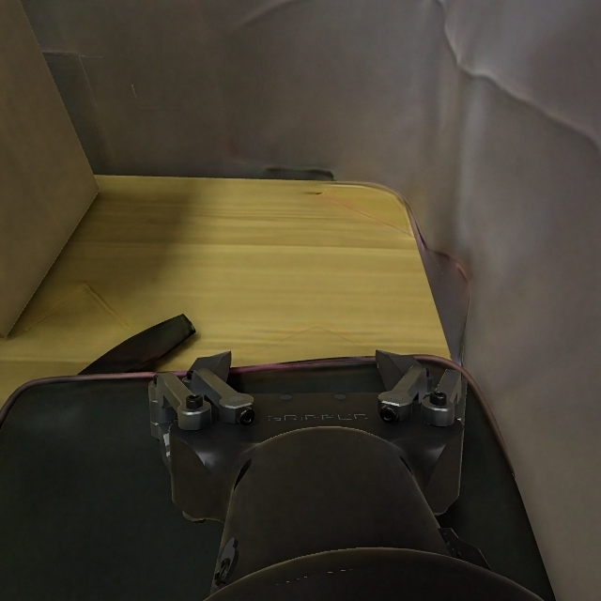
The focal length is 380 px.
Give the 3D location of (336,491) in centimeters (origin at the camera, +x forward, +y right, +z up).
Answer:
(6.9, 0.7, -3.5)

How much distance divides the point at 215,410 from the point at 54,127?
288mm

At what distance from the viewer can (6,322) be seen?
251mm

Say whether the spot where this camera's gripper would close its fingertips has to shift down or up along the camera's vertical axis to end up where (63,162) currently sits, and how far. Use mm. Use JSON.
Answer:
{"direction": "up", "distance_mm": 143}

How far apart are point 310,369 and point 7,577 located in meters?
0.159

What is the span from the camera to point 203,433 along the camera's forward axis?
114 millimetres

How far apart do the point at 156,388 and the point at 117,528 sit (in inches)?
2.70

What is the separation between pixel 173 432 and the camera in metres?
0.115

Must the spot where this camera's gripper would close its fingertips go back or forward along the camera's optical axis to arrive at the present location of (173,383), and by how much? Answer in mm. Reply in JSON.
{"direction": "back", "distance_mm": 100}

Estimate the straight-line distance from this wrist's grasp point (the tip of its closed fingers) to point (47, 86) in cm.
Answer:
27.5

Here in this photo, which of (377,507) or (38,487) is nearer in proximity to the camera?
(377,507)

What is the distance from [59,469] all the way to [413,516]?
17.8 centimetres

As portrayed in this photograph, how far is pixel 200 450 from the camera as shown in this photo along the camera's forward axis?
0.352 feet

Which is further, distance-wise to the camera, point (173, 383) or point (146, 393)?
point (146, 393)

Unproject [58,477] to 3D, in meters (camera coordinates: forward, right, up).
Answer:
(0.177, -0.112, -0.082)

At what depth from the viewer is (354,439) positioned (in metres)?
0.088

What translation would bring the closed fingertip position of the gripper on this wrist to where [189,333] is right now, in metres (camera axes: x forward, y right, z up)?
(0.012, -0.074, 0.010)

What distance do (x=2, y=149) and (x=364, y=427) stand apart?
280mm

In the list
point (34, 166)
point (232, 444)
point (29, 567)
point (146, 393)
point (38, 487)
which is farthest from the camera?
point (34, 166)

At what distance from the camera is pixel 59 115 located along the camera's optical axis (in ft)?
0.984

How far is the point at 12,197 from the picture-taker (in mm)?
253

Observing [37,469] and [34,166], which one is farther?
[34,166]

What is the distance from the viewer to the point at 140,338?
243mm

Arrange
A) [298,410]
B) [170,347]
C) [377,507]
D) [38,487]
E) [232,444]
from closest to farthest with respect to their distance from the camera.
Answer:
1. [377,507]
2. [232,444]
3. [298,410]
4. [38,487]
5. [170,347]

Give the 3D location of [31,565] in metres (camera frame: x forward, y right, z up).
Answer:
(0.153, -0.109, -0.107)

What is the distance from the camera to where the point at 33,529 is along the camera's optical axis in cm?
16.2

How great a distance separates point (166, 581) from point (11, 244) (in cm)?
22.8
